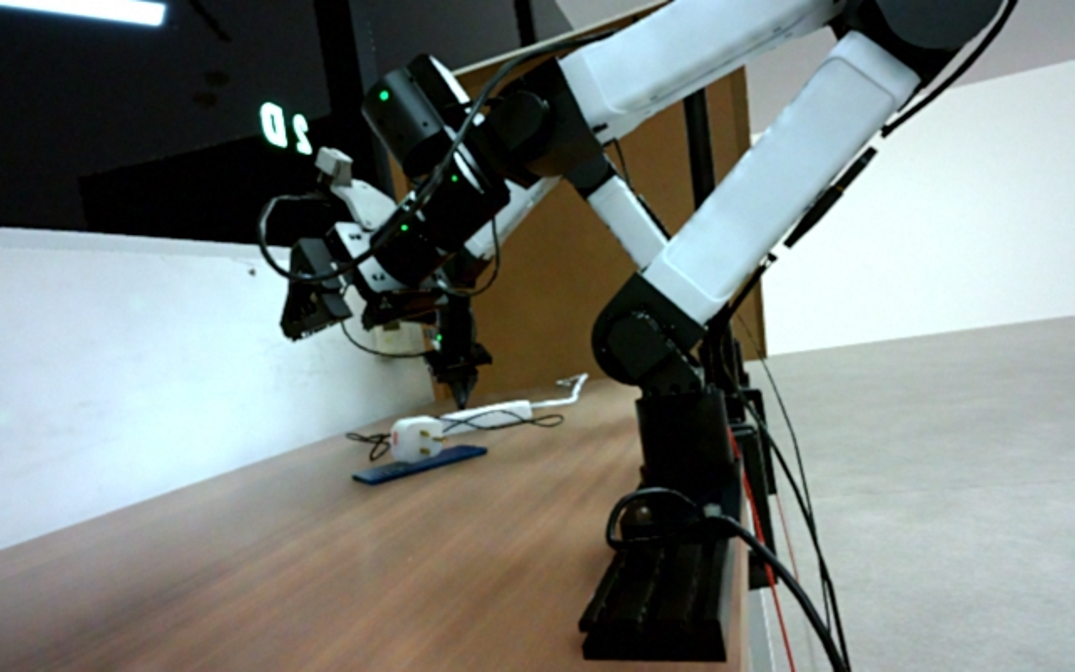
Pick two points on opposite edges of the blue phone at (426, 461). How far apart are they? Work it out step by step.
True size ≈ 16.6 cm
Edges: (356, 481), (486, 446)
Apparent size = √((486 − 356)² + (481 − 446)²) = 135 px
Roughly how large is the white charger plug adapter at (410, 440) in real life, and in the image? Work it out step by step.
True size ≈ 6.3 cm
Edges: (391, 443), (441, 437)
Apparent size = √((441 − 391)² + (443 − 437)²) = 50 px
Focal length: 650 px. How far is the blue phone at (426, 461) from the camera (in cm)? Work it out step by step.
Depth = focal length × true size / apparent size = 650 × 16.6 / 135 = 79.9 cm
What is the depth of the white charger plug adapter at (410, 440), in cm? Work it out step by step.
Depth = focal length × true size / apparent size = 650 × 6.3 / 50 = 81.9 cm
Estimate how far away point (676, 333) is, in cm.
42.8
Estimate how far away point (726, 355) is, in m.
0.677
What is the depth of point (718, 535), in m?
0.361
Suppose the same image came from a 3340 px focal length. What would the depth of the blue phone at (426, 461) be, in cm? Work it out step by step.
Depth = focal length × true size / apparent size = 3340 × 16.6 / 135 = 410.7 cm
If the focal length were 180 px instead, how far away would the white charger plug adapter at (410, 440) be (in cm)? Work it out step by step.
Depth = focal length × true size / apparent size = 180 × 6.3 / 50 = 22.7 cm
